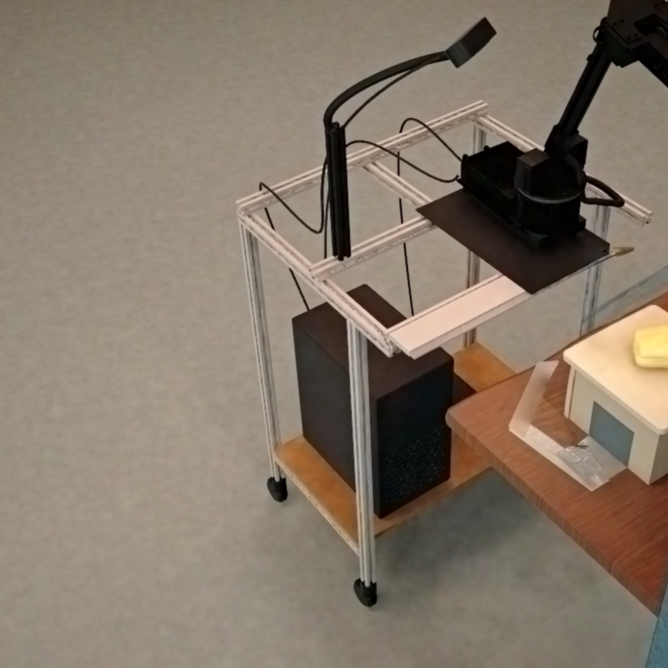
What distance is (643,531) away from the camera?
1.148 m

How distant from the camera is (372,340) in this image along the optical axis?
4.732 feet

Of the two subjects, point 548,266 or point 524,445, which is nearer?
point 524,445

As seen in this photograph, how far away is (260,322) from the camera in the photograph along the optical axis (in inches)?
71.27

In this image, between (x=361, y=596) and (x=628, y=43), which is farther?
(x=361, y=596)

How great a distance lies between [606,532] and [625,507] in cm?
4.4

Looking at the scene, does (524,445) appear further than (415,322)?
No

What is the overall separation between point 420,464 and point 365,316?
46.3 cm

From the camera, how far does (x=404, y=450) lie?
178.2cm

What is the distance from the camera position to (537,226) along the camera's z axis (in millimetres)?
1479

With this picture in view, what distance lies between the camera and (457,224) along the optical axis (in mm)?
1563

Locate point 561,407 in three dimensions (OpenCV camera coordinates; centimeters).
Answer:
(27.7, 8.9, 129.1)

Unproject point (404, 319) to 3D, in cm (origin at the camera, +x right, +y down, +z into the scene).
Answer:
(12.0, -2.5, 180.5)

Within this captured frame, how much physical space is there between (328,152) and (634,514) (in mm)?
605

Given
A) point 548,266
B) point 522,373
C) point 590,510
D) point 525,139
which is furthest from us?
point 525,139

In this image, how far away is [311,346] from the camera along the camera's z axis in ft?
5.895

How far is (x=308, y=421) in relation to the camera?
1.956 meters

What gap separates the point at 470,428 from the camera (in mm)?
1273

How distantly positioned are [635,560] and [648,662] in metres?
0.175

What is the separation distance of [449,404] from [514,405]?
494 millimetres

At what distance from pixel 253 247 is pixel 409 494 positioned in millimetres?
523

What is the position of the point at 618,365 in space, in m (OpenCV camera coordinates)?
(0.320, 0.035, 1.194)

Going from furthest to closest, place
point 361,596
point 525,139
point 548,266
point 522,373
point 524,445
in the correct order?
point 361,596 > point 525,139 > point 548,266 > point 522,373 > point 524,445
